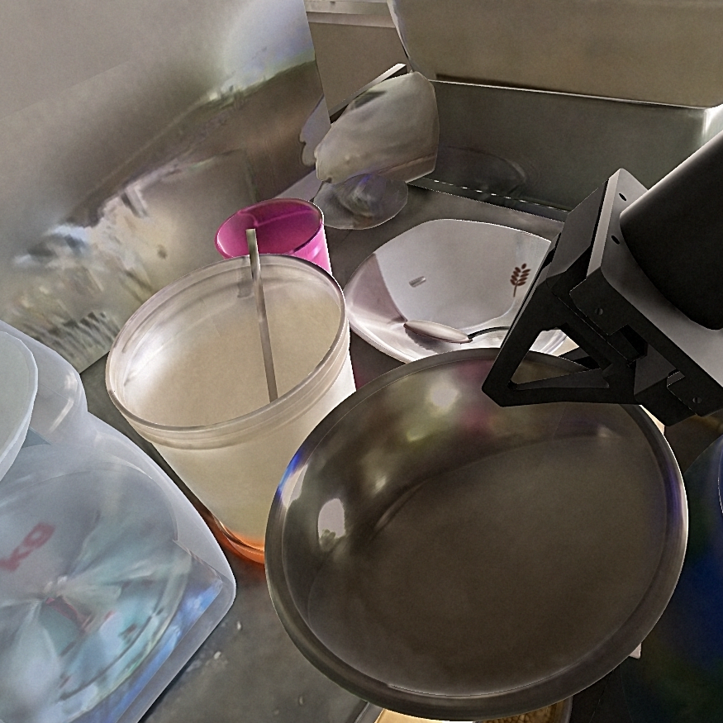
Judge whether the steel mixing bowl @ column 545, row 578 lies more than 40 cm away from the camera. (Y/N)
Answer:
N
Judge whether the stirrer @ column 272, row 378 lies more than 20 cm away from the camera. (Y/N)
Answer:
Y
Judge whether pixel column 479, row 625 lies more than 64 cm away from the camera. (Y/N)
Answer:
N
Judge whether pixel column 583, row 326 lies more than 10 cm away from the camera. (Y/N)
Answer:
Y
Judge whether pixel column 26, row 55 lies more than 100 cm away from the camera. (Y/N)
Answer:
N
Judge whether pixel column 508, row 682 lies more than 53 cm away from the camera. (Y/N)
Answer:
N
